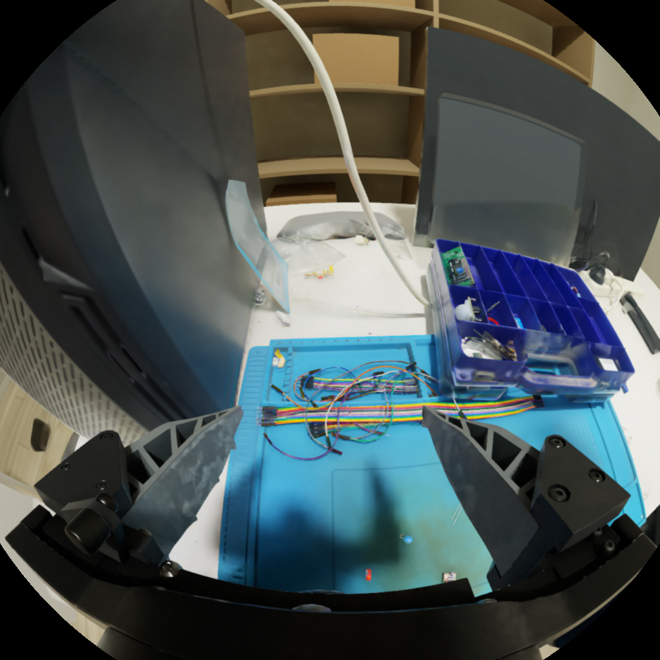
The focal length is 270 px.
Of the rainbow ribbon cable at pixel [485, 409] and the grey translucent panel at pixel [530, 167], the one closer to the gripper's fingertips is the rainbow ribbon cable.
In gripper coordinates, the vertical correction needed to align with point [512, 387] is 0.037 meters down.
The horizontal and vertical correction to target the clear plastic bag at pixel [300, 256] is 0.049 meters left and 0.103 meters up.
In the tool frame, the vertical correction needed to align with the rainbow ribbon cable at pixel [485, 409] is 0.053 meters down.
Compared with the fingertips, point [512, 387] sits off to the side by 0.189 meters right.
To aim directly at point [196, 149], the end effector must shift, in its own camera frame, up.
